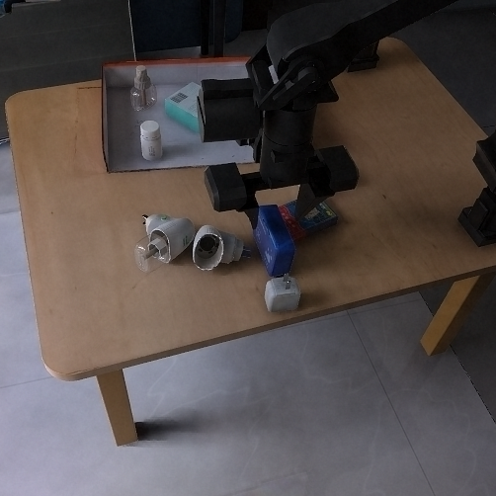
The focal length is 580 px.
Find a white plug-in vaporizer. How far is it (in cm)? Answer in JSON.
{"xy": [211, 238], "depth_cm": 81.6}
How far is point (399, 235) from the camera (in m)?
0.875
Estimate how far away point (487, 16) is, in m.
2.077
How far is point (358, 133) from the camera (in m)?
1.015
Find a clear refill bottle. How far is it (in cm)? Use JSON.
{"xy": [142, 98], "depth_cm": 99.6}
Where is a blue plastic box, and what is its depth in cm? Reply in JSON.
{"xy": [275, 261], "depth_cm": 78.3}
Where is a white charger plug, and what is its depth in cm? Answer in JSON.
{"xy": [285, 293], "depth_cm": 74.8}
